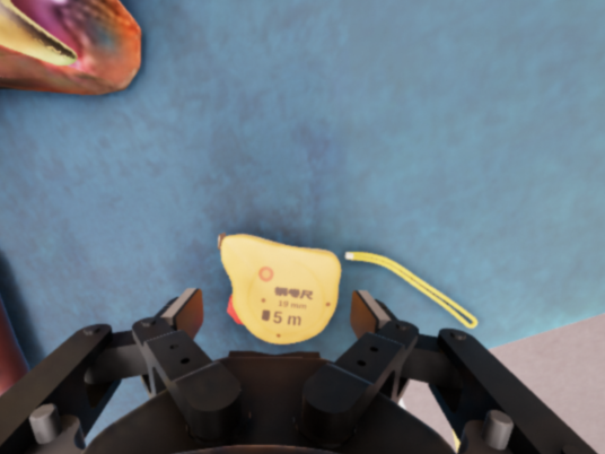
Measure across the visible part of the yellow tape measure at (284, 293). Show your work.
Physical size ≈ 6.6 cm
Opposite edges: (231, 283), (336, 303)
Size in the image = √((336 − 231)² + (303 − 283)²) = 107 px
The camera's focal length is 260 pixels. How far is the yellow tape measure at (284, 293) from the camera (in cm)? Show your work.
Depth = focal length × physical size / size in the image = 260 × 6.6 / 107 = 16.0 cm
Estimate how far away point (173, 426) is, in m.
0.061
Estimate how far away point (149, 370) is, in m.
0.087
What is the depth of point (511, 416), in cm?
6.4
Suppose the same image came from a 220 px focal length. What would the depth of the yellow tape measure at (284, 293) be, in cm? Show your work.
Depth = focal length × physical size / size in the image = 220 × 6.6 / 107 = 13.6 cm
